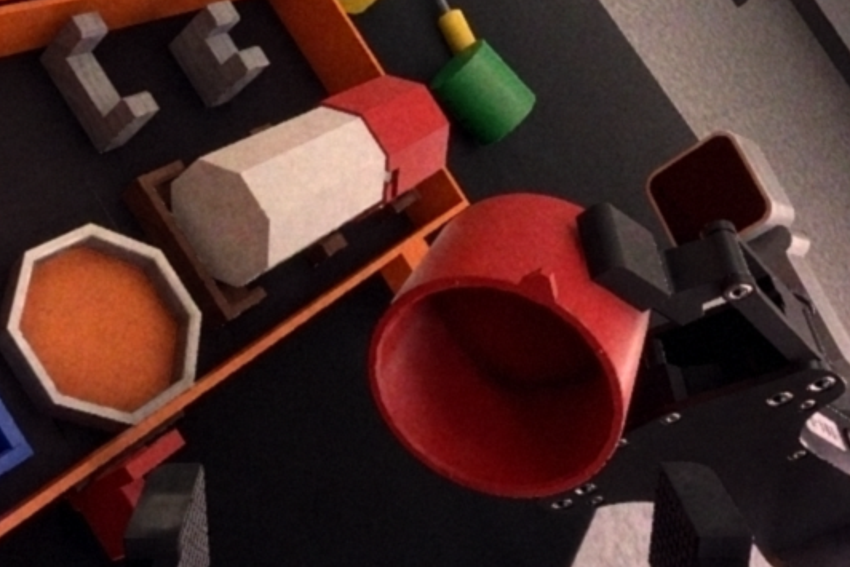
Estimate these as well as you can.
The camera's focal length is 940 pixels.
How far to the side of the end effector does the green beaker at [473, 103] lie?
My estimate is 48 mm right.

What is the fingertip distance to the canister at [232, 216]?
203 mm in a straight line.

Forward gap along the tool axis between gripper tips and the green beaker at [473, 103]?
Around 378 mm to go.

How far must the arm move sideways so the gripper is aligned with the red beaker at [497, 393]?
24 mm right, approximately.

If I want the fingers aimed exactly at the point at [313, 561], how do I shift them without going forward?
29 mm left and 136 mm down to line up with the point at [313, 561].

Estimate the distance from the fingertips to the point at [523, 446].
The point at [523, 446] is 82 mm away.

